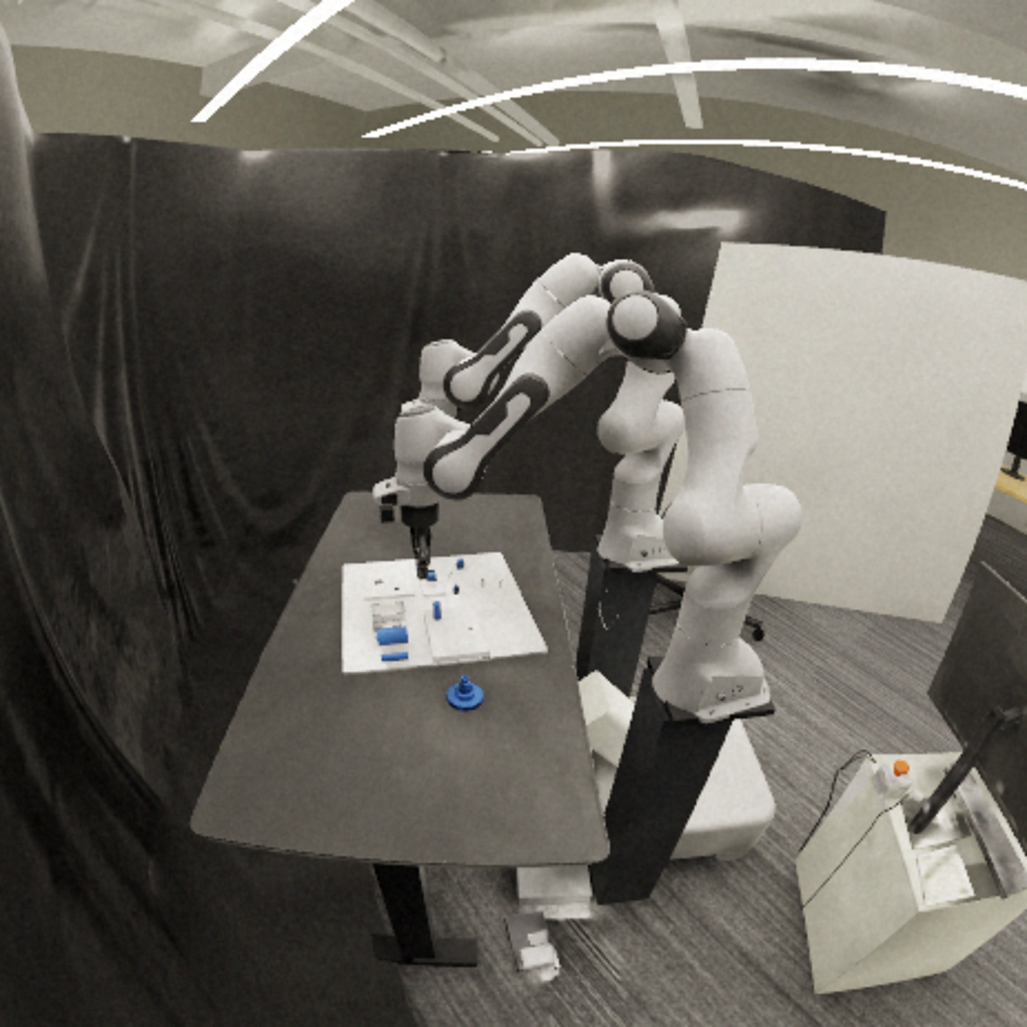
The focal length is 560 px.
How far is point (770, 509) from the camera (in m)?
0.768
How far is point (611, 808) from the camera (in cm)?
118.6
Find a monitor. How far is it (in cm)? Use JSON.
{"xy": [1008, 682], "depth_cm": 75.4}
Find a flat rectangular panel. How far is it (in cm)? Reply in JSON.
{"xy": [937, 883], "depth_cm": 73.1}
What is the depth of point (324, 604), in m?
1.144
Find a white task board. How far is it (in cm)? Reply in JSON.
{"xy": [371, 606], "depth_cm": 113.9}
